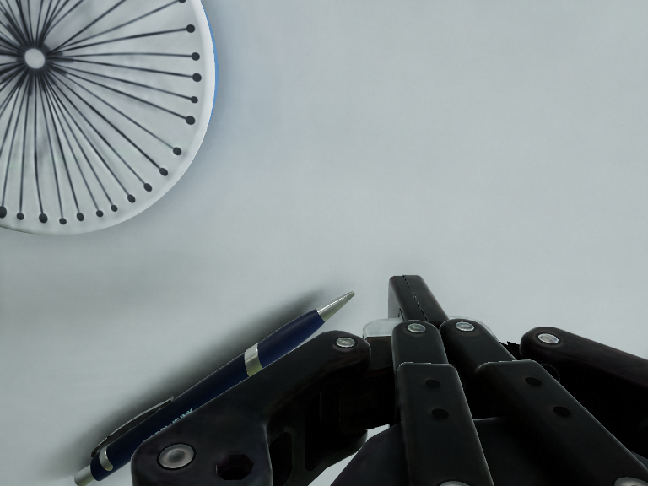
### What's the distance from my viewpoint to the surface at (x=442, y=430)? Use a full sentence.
Relative to the camera, the surface at (x=442, y=430) sits at a depth of 8.3 centimeters.

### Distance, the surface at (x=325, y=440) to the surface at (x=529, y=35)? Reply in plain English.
Straight-line distance, the surface at (x=325, y=440) to the surface at (x=529, y=35): 15.5 centimeters.

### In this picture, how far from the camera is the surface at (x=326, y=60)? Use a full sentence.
The surface at (x=326, y=60) lies at roughly 18.1 centimeters from the camera.

